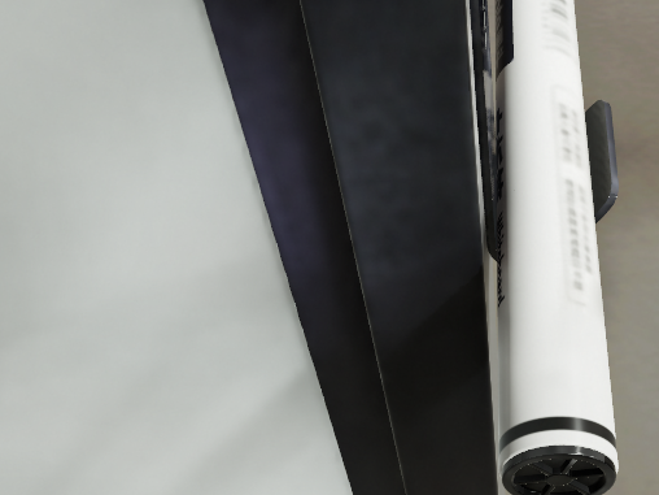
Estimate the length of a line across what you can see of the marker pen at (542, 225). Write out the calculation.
True size ≈ 1.5 cm
Opposite edges: (497, 230), (593, 221)
Apparent size = √((593 − 497)² + (230 − 221)²) = 96 px
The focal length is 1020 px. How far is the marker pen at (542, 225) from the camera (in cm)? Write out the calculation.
Distance = focal length × true size / apparent size = 1020 × 1.5 / 96 = 15.9 cm
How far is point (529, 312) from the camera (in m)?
0.14
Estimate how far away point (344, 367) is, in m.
0.20
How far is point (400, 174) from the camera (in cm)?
14.0
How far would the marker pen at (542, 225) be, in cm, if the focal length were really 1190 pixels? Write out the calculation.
Distance = focal length × true size / apparent size = 1190 × 1.5 / 96 = 18.6 cm
